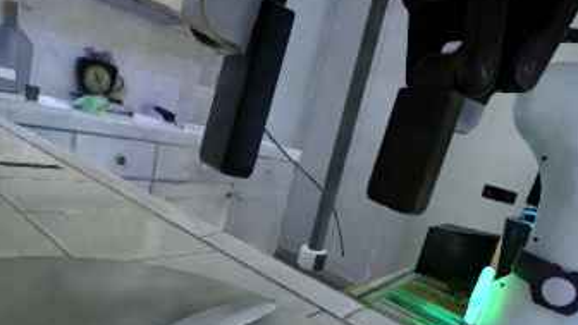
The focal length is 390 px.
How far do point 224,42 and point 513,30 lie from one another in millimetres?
106

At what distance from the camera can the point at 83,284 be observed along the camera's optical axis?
6.85 inches

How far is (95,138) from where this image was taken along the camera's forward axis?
1377 millimetres

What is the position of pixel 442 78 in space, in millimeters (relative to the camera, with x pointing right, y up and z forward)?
(45, 23, 120)

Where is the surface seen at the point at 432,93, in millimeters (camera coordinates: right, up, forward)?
(42, 19, 120)

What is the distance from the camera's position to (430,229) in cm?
77.2

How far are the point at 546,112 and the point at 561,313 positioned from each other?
24.7 cm

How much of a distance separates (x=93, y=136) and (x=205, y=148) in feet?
4.702

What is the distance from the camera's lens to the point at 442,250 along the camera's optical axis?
78.4 centimetres

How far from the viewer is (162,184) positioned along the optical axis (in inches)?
63.47

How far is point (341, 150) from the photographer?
76.6 cm

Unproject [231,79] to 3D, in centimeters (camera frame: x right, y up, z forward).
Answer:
(-1.3, 1.8, 9.3)

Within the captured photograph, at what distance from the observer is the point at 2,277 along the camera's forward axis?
0.524 ft

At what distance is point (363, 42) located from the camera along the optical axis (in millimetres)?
754

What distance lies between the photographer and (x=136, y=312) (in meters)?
0.173
